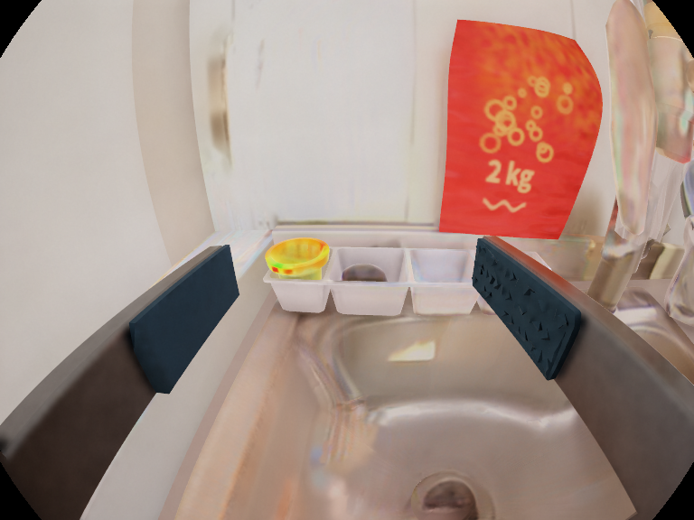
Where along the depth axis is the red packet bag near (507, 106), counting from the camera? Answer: 20.2 cm
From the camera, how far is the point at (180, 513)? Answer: 9.8 cm
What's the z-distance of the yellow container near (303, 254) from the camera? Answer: 29.3 cm
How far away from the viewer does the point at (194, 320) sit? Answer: 6.6 cm
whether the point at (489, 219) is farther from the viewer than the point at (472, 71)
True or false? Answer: true
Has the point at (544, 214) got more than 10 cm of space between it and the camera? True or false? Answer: true
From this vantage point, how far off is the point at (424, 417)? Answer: 32.9 cm
